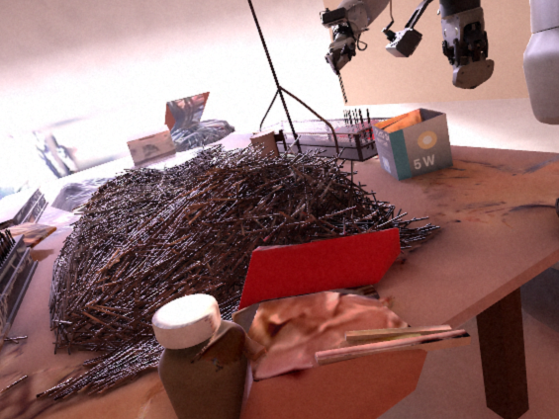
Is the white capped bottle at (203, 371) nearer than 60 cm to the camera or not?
yes
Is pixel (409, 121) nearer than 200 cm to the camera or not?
yes
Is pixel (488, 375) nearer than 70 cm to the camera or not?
no
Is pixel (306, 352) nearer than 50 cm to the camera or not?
yes
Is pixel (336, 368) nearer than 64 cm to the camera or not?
yes
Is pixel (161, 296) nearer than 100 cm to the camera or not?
yes
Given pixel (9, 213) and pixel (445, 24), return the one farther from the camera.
pixel (9, 213)
